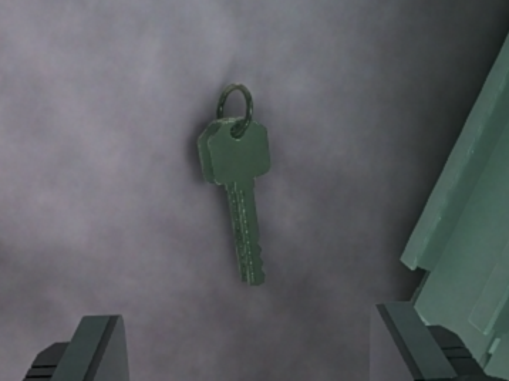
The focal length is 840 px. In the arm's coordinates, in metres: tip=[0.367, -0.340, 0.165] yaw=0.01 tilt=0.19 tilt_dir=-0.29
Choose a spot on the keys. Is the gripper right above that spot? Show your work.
Keys: at (231, 148)
Going straight down, the gripper lands at: (165, 183)
Offset right in the picture: about 0.021 m
Offset up in the picture: about 0.012 m
Picture right, in the arm's axes = (cos(yaw), sin(yaw)) = (cos(0.01), sin(0.01)) = (1.000, 0.010)
Picture up, in the arm's axes = (-sin(yaw), cos(yaw)) = (-0.010, 1.000)
Move = offset right * picture right + offset up * picture up = 0.021 * (1.000, 0.010) + 0.012 * (-0.010, 1.000) = (0.021, 0.012) m
Goal = tip + move = (0.367, -0.340) + (0.021, 0.012) = (0.388, -0.328) m
Distance to move = sqrt(0.021^2 + 0.012^2) = 0.024 m
Lined up (within 0.02 m)? 0.024 >= 0.02, so no
